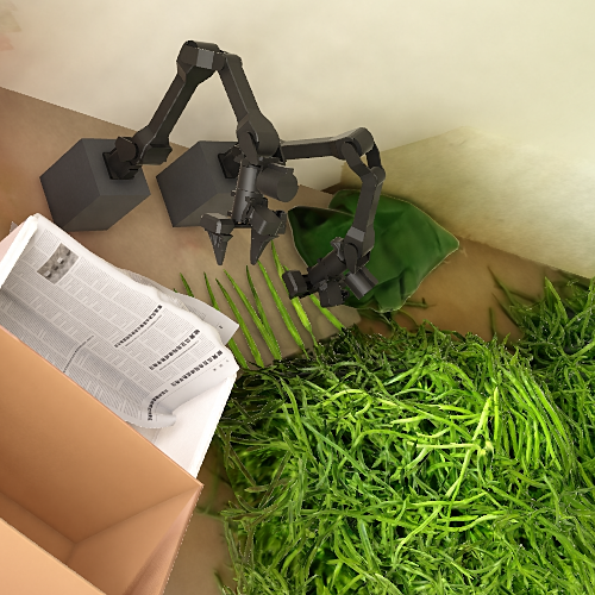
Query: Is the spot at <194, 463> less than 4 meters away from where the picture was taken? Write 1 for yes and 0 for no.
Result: 1
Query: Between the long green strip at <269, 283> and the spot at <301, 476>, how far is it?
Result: about 0.61 meters
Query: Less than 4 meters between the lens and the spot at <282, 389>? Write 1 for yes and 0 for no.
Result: 1
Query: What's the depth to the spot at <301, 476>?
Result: about 2.85 meters
